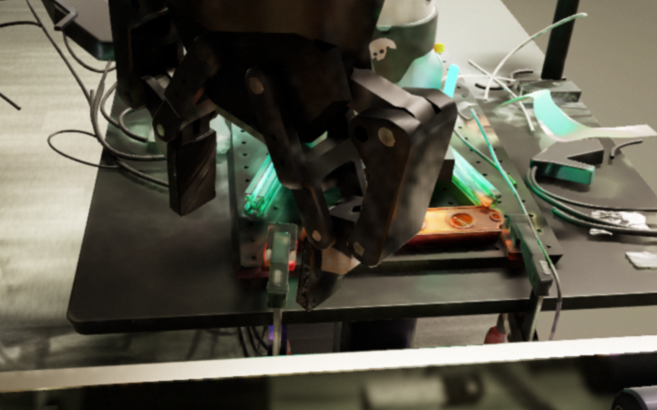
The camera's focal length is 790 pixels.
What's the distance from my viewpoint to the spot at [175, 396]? 55.3 centimeters
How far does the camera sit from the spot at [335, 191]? 81.1 centimeters
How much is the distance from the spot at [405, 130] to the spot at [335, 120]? 4.9 centimeters
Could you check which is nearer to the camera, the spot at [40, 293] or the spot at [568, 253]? the spot at [568, 253]
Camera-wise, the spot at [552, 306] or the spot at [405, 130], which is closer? the spot at [405, 130]
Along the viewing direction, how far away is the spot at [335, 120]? 27.2 centimeters
